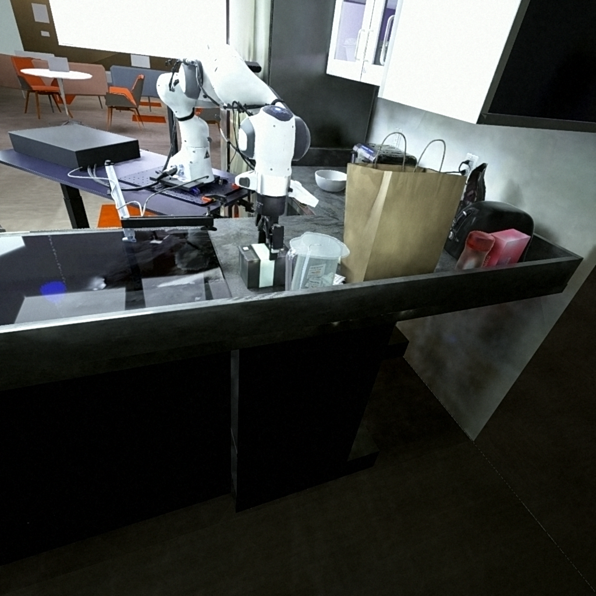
Would you say the white bowl at (334, 183) is behind the canister at (479, 240), depth-wise, from the camera's view?
Answer: yep
Find the distance between the pitcher at (309, 249) and the camera. Give it in millimetres.
Answer: approx. 768 mm
How far from the camera would you say the spot at pixel (529, 269) is? Give it in millimetres.
Answer: approx. 1041 mm
Now determine: the brown paper bag at (378, 204) or the spot at pixel (137, 503), which is farther from the camera?
Answer: the spot at pixel (137, 503)
